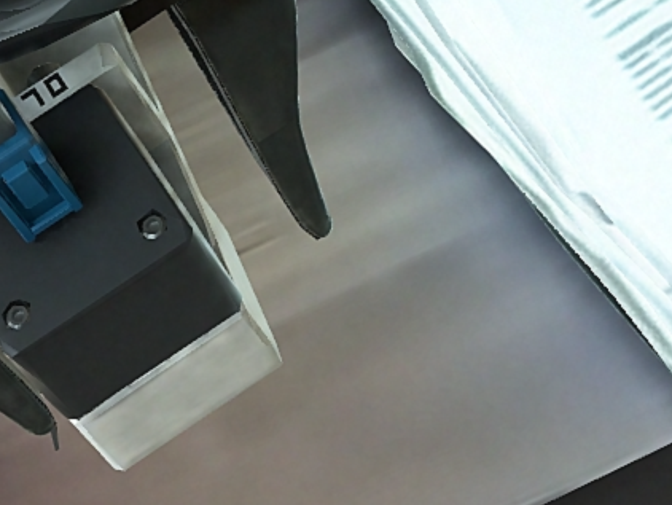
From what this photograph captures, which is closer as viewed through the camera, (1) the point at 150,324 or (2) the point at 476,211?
(1) the point at 150,324

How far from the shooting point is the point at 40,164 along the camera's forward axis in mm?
416

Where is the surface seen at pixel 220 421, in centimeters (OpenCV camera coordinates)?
(-3.2, 4.7, 89.9)

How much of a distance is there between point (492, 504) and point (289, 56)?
36.7cm

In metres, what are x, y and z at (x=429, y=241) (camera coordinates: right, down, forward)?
(0.026, -0.003, 0.906)

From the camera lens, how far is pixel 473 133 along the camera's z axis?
2.976 ft

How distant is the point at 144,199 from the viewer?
0.427m

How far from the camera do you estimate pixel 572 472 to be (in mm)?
872

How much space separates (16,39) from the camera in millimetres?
420

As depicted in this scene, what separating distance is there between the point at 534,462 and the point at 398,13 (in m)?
0.137

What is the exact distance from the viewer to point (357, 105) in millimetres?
926

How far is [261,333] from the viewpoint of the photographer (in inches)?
17.80

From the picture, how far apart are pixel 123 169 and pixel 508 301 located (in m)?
0.471

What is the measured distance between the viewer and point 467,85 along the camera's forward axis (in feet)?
2.983

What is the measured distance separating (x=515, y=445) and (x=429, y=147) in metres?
0.093

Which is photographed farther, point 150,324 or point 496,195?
point 496,195

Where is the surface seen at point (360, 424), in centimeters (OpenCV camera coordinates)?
(0.7, 4.7, 89.0)

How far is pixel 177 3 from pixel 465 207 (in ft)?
1.342

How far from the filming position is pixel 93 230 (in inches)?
16.82

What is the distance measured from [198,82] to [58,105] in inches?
19.84
